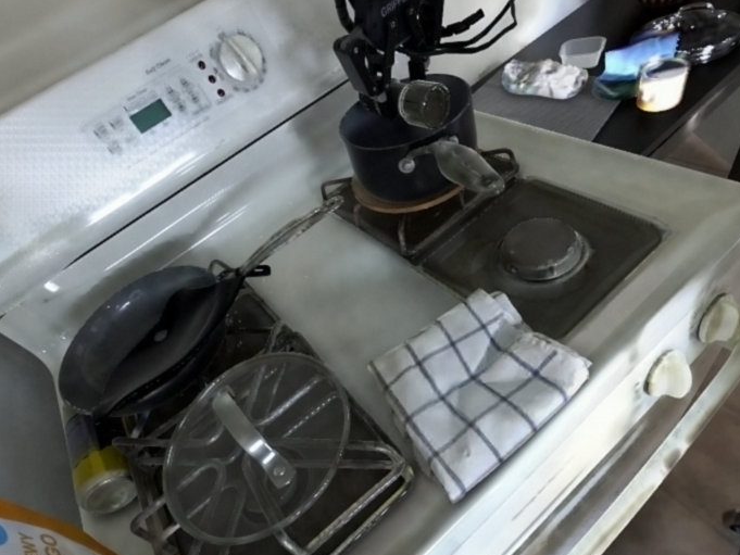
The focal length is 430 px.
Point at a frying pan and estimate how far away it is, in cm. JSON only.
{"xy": [112, 347], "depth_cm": 54.4}
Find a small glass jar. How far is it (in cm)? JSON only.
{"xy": [416, 97], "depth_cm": 47.1}
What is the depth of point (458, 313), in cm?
42.2
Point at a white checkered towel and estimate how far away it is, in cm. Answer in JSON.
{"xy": [473, 362], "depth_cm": 40.8}
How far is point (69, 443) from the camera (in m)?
0.460
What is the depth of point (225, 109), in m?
0.570
